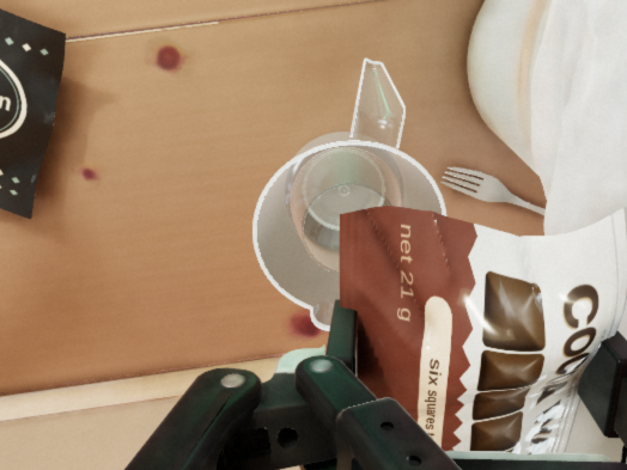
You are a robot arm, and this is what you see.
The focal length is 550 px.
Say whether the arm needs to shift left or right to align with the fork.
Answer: right
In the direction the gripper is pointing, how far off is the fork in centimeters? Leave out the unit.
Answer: 34.7
